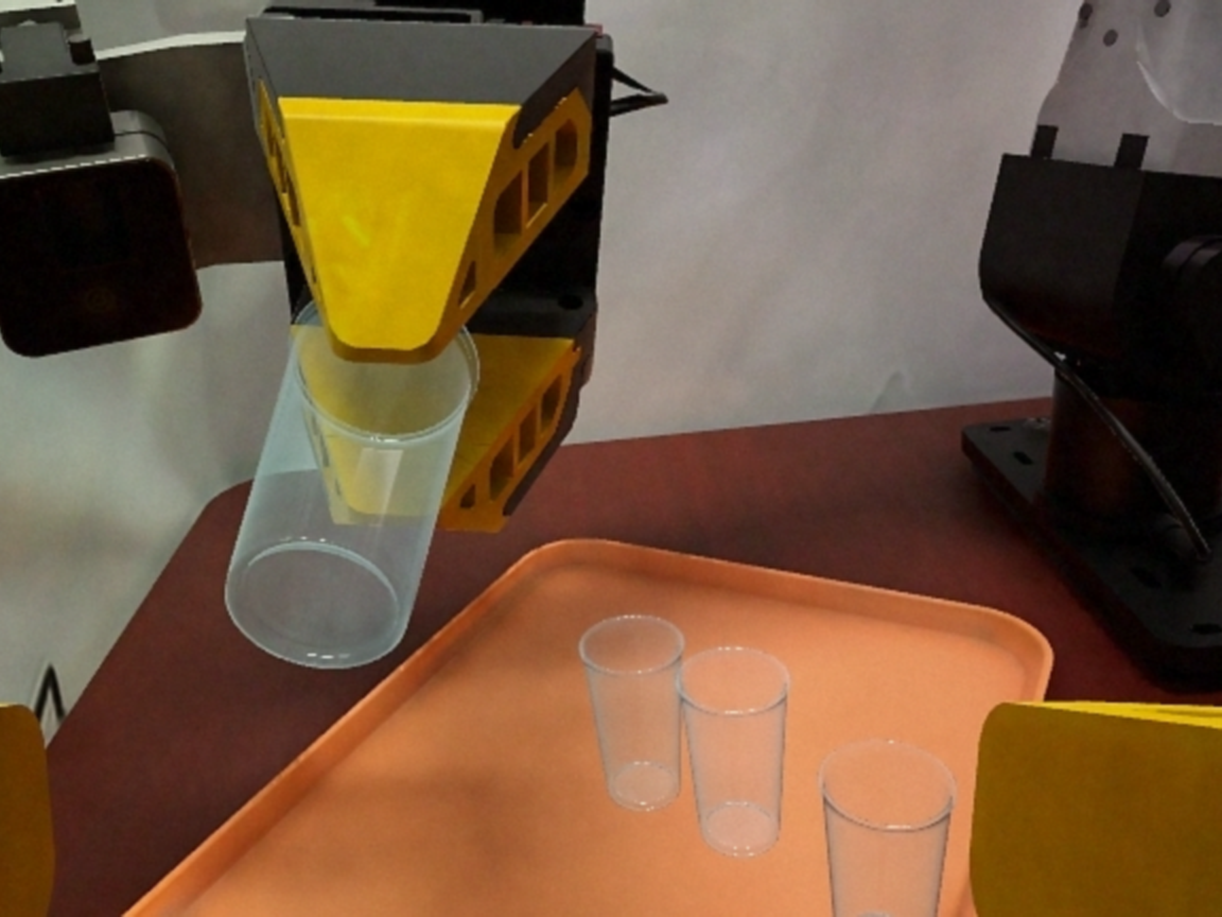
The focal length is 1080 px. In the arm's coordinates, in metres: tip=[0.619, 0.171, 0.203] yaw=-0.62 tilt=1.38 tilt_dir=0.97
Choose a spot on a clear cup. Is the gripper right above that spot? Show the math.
Clear cup: at (374, 421)
Going straight down, the gripper lands: below the image
Gap right in the image ≈ -0.018 m
Gap up in the image ≈ 0.082 m
Image right, in the arm's axes = (cos(yaw), sin(yaw)) = (cos(-0.62), sin(-0.62)) = (0.814, -0.581)
Image up, in the arm's axes = (-sin(yaw), cos(yaw)) = (0.581, 0.814)
Move = gap right × image right + gap up × image up = -0.018 × (0.814, -0.581) + 0.082 × (0.581, 0.814) = (0.033, 0.077) m
Target = tip + move = (0.619, 0.171) + (0.033, 0.077) = (0.652, 0.248) m
Distance to move = √(0.033² + 0.077²) = 0.084 m
Lined up (within 0.02 m)? 0.084 ≥ 0.02, so no
